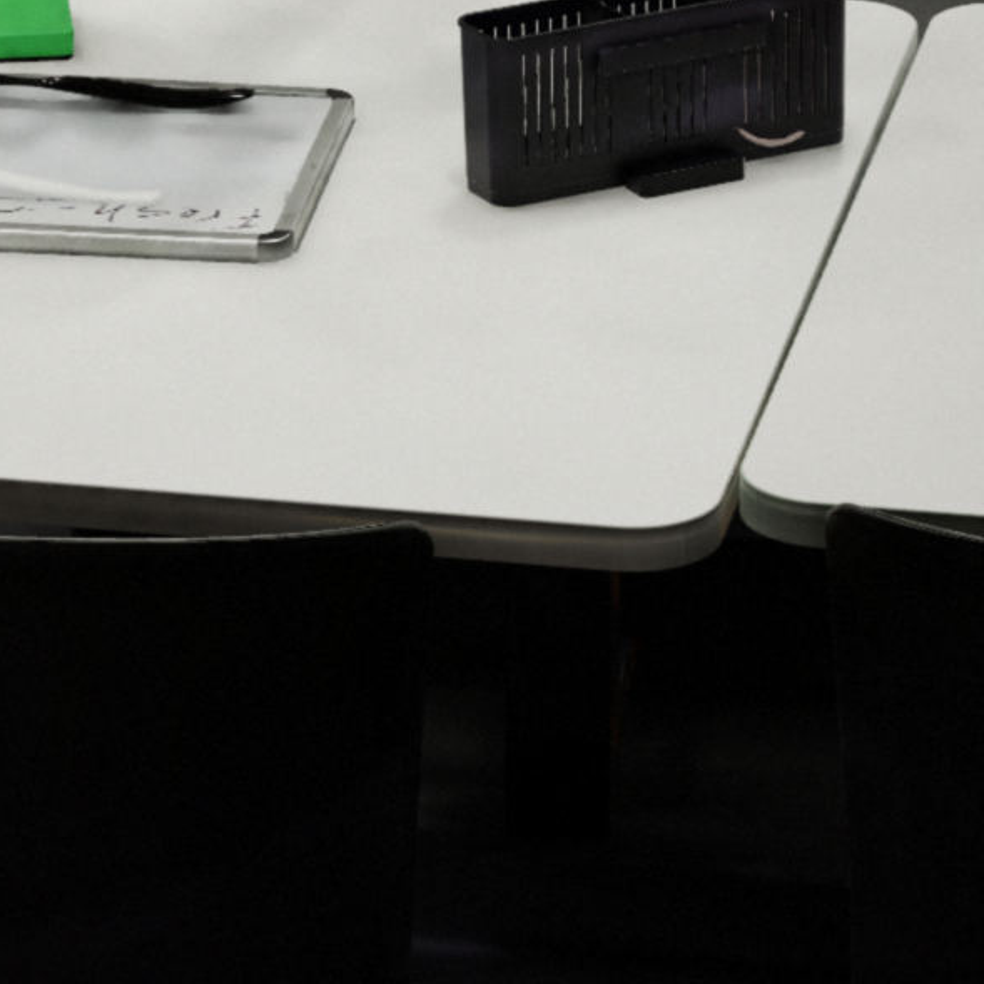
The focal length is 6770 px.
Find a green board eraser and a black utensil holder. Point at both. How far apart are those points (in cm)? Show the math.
Green board eraser: pixel (45, 25), depth ≈ 454.1 cm
Black utensil holder: pixel (625, 72), depth ≈ 425.8 cm
Gap in the image plane ≈ 37.0 cm
Depth gap = 454.1 − 425.8 = 28.3 cm
Total distance = √(gap in the image plane² + depth gap²) = √(37.0² + 28.3²) = 46.6 cm
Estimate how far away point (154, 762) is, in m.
3.65
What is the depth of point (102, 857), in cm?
366.5
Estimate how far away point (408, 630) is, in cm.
369.1
